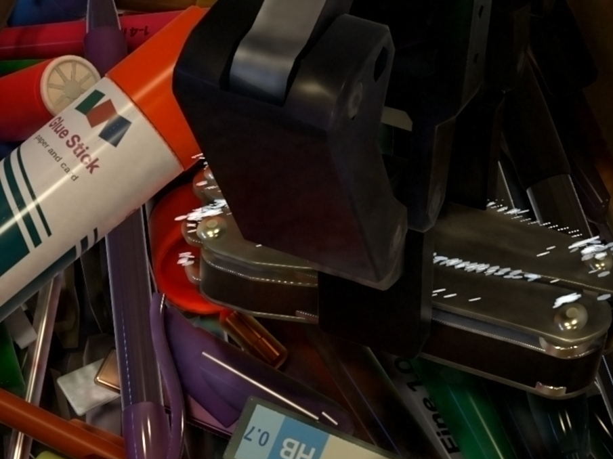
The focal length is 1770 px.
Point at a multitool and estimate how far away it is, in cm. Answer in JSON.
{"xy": [565, 304], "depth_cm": 34.5}
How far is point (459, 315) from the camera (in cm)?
35.2
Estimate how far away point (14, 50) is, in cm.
44.4
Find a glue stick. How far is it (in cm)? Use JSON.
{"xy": [93, 145], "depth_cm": 37.7}
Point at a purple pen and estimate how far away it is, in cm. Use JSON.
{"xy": [135, 346], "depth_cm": 38.9}
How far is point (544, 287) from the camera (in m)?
0.35
